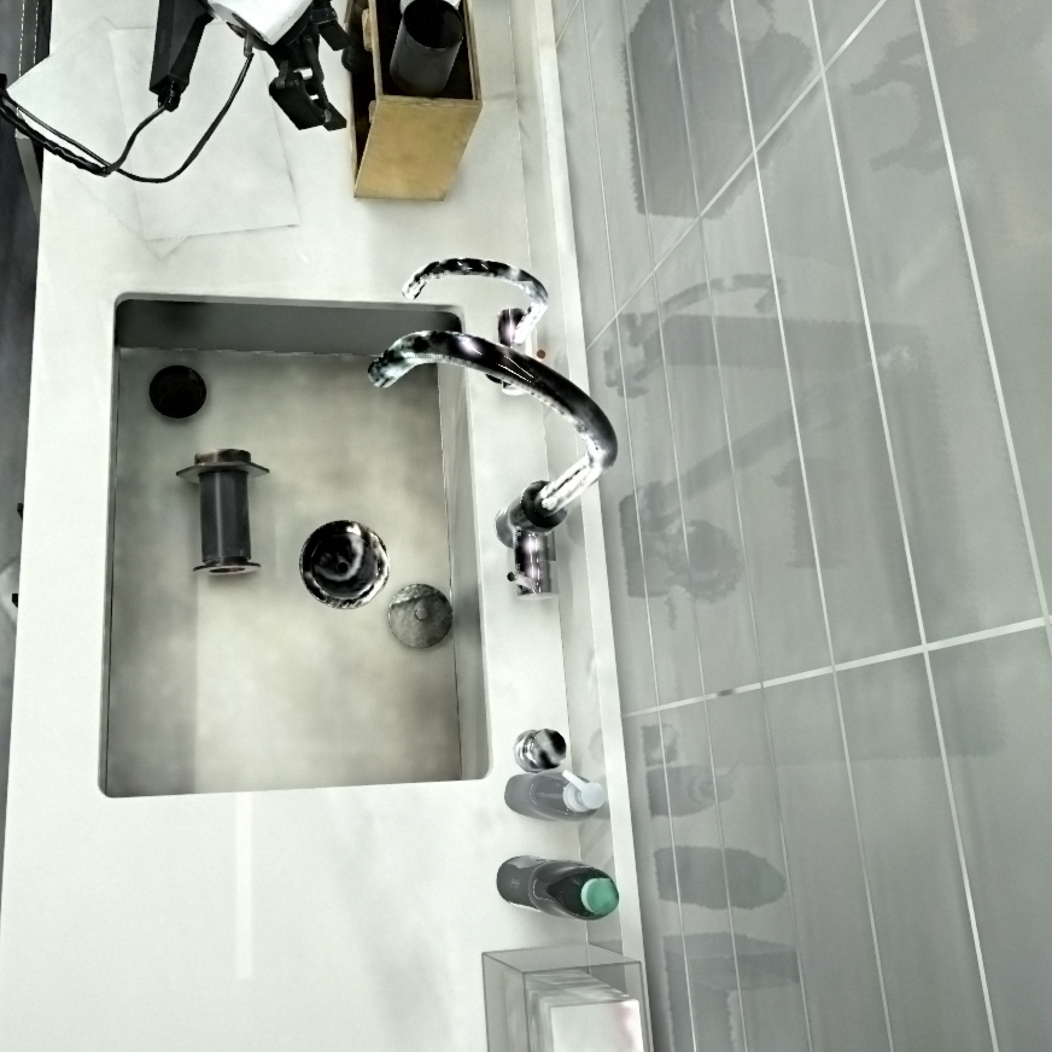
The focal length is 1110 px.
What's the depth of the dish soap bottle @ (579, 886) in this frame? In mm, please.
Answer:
989
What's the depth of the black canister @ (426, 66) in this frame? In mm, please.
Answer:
1152
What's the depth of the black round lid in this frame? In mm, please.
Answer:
1422
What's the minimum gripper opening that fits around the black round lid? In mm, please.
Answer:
71
